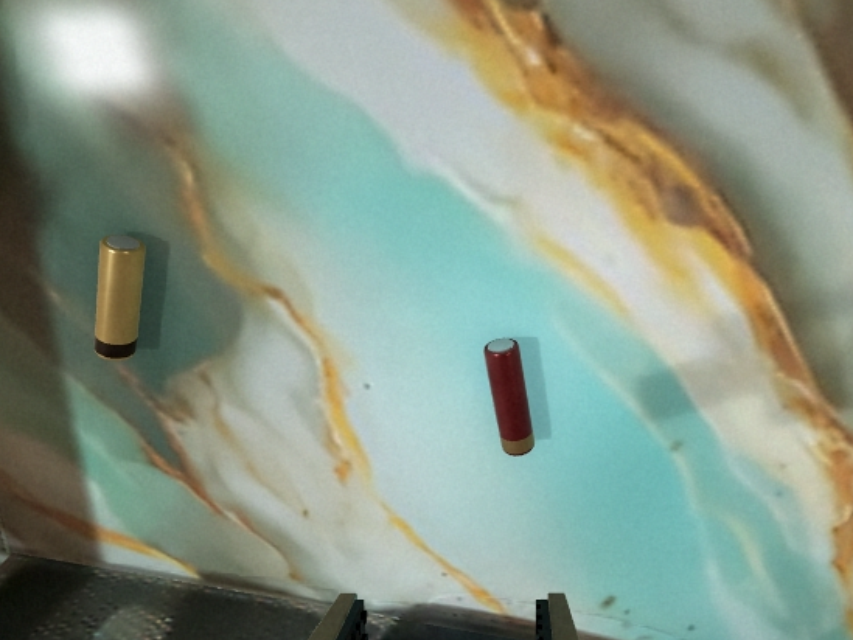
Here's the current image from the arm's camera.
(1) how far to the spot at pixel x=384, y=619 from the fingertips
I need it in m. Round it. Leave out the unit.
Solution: 0.19
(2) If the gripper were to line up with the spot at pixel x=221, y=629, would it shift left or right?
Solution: left
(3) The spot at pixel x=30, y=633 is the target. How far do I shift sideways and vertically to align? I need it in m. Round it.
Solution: 0.20 left, then 0.07 down
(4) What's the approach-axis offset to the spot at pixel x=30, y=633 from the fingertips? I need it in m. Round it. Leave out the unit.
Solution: 0.12
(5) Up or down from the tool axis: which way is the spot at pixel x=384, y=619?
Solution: down
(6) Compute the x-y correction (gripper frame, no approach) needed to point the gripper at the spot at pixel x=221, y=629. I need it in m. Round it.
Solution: 0.13 left, then 0.08 down
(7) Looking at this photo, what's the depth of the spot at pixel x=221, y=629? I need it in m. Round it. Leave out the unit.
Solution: 0.29
